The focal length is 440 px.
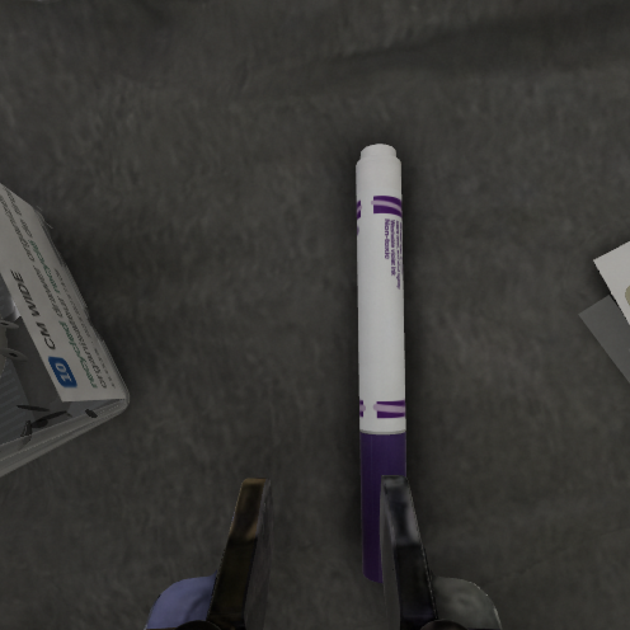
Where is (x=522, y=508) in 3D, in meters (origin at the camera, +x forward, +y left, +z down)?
(0.143, -0.070, 0.066)

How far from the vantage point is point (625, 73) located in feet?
0.492

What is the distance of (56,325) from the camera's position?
131 mm

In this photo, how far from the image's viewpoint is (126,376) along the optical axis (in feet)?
0.526

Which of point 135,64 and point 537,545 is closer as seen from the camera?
point 537,545

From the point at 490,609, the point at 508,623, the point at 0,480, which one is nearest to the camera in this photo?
the point at 490,609

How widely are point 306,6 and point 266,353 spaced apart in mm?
118

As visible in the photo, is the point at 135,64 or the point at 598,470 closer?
the point at 598,470

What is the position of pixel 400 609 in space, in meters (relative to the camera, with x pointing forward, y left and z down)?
(0.078, -0.016, 0.054)

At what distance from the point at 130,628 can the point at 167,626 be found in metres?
0.096

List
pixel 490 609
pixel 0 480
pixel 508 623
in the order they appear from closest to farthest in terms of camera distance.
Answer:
pixel 490 609 < pixel 508 623 < pixel 0 480

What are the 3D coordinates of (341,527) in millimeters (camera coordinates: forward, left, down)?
(146, -9, 73)

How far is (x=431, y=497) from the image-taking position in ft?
0.474

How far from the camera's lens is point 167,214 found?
0.164m

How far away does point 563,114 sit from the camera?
153mm

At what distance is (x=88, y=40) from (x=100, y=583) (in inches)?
7.47

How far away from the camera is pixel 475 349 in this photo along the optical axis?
15.0cm

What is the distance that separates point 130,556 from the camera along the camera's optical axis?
15.0cm

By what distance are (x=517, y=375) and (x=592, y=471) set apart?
0.137ft

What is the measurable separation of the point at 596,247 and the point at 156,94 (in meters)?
0.163

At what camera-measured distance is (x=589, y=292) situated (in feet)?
0.485

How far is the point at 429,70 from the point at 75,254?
13.7cm
